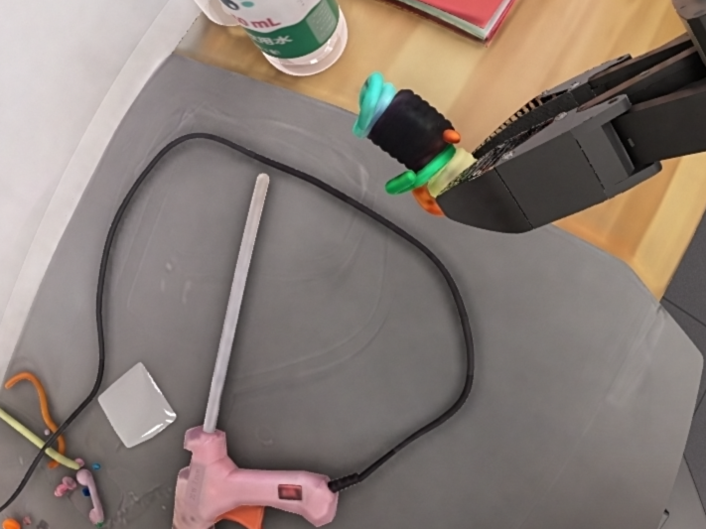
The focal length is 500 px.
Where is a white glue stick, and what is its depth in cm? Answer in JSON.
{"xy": [227, 336], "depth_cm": 32.2}
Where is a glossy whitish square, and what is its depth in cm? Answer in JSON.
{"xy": [128, 413], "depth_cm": 35.3}
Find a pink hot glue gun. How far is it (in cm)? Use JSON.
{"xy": [196, 511], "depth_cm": 32.1}
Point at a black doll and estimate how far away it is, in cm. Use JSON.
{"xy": [385, 113], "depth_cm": 19.8}
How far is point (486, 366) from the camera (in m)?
0.296
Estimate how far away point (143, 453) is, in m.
0.359
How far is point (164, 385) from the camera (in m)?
0.351
